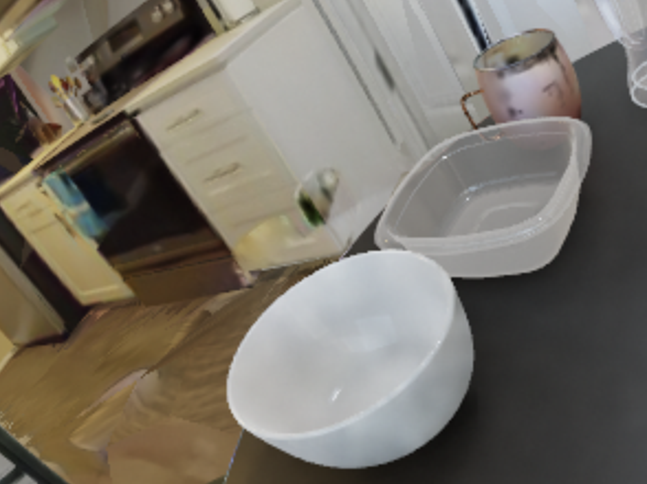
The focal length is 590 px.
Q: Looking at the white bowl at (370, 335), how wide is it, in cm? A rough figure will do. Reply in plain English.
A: 15 centimeters or so.
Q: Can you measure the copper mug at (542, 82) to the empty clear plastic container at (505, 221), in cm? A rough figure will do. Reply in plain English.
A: Roughly 13 centimeters in a straight line.
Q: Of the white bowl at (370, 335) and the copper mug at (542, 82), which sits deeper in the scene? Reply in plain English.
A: The copper mug, it's more distant.
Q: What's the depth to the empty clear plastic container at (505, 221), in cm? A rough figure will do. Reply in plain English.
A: Close to 49 centimeters.
